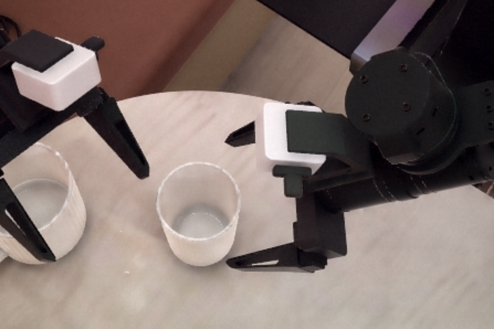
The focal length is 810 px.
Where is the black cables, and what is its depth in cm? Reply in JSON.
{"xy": [17, 27], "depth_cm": 121.0}
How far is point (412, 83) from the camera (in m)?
0.487
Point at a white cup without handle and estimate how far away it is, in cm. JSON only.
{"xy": [185, 212], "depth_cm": 78.9}
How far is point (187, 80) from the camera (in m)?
1.499
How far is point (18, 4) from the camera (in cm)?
123.6
